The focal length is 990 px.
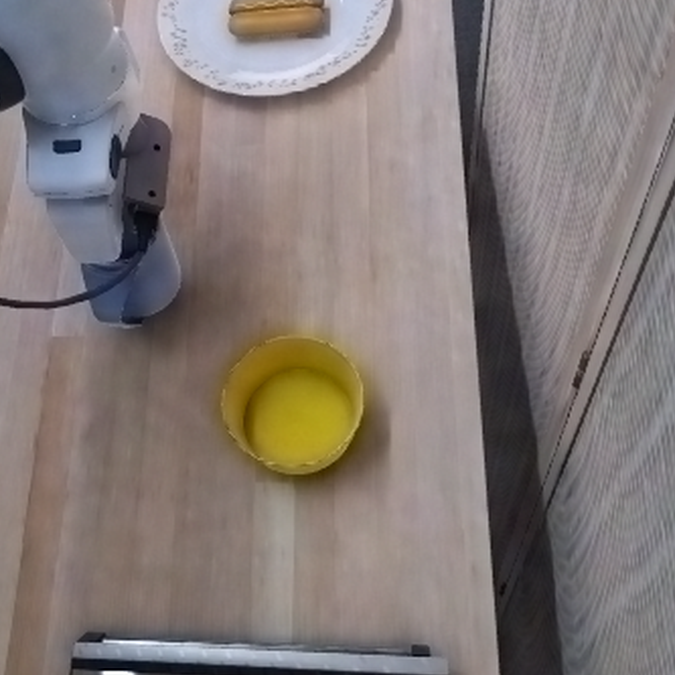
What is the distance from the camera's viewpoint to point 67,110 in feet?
2.243

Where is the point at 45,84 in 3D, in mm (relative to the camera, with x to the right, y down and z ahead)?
(-203, -177, 660)

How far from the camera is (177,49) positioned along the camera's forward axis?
3.466 feet

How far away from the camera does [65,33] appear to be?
625 mm

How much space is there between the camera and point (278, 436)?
871mm

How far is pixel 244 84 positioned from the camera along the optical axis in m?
1.031

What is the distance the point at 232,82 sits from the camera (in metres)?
1.033

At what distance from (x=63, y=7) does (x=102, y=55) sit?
0.196 ft

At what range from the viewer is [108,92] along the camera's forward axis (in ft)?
2.264

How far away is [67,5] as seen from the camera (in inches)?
24.06

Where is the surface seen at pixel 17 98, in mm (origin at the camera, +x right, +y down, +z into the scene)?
(-222, -167, 657)

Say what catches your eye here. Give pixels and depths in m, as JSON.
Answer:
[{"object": "yellow container", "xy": [305, 426], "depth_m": 0.874}, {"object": "white plate", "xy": [319, 57], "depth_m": 1.053}]
